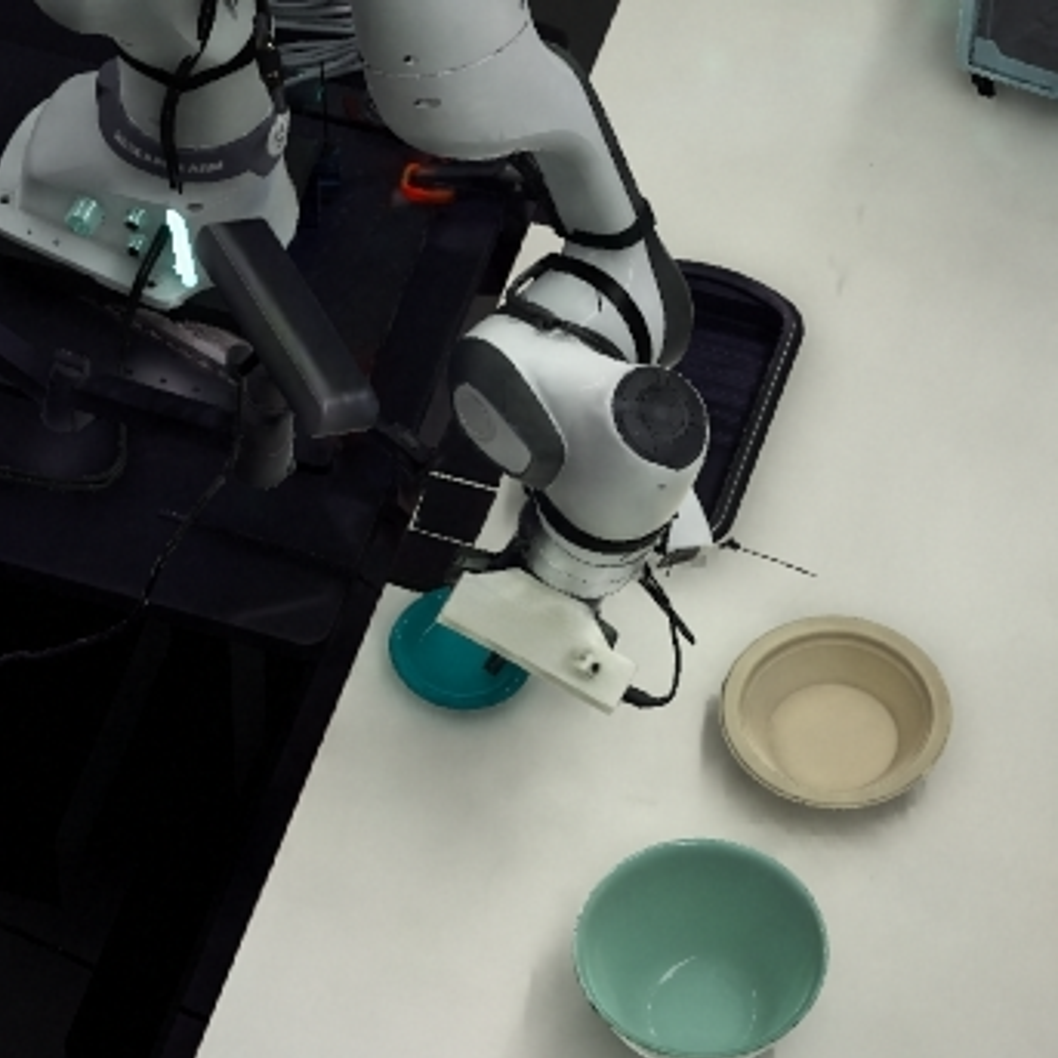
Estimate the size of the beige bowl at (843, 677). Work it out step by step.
True span ≈ 15.9 cm
Opposite edges: (718, 710), (952, 710)
Apparent span = 952 - 718 = 234 px
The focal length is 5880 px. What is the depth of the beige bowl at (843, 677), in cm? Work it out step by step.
Distance = focal length * true span / apparent span = 5880 * 15.9 / 234 = 399.5 cm
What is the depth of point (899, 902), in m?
3.973
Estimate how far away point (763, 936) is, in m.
3.919
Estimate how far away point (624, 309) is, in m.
3.843
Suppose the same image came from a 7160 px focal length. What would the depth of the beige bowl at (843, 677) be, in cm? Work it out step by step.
Distance = focal length * true span / apparent span = 7160 * 15.9 / 234 = 486.5 cm
